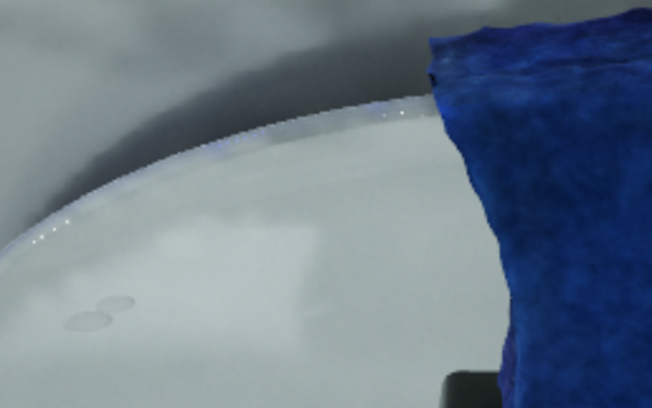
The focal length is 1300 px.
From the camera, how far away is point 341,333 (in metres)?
0.253

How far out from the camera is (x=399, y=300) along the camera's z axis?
0.797ft

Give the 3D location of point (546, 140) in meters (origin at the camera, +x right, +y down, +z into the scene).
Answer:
(0.022, -0.006, 0.129)

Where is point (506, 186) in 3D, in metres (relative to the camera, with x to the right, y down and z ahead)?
(0.018, -0.002, 0.131)

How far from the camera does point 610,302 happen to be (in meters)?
0.133

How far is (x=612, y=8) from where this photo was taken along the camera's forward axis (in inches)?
7.50

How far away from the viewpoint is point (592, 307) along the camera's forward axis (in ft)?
0.439

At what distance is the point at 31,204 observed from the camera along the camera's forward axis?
0.787 feet

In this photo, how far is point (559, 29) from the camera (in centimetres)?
14.0

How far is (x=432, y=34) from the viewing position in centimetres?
19.8

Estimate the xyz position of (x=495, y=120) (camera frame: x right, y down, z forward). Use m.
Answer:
(0.017, -0.008, 0.129)

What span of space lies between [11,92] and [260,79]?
42 millimetres

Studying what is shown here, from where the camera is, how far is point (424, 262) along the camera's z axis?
23.1 cm

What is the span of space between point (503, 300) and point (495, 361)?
0.067 feet
